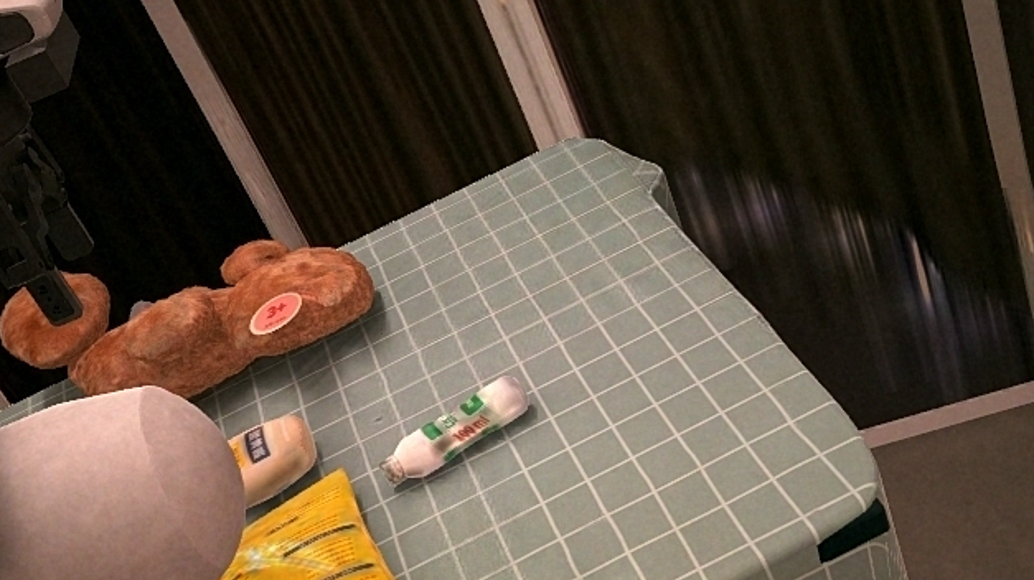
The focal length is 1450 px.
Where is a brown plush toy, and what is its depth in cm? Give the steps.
Position in the image: (193, 332)
Edges: (10, 352), (372, 297)
Span in the image = sqrt((372 - 10)^2 + (352 - 297)^2) = 366 px
Physical span: about 35.2 cm
Distance = focal length * physical span / span in the image = 1450 * 35.2 / 366 = 139.5 cm
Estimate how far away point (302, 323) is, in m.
1.36
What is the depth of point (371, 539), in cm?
112.8
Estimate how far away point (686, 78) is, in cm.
178.3
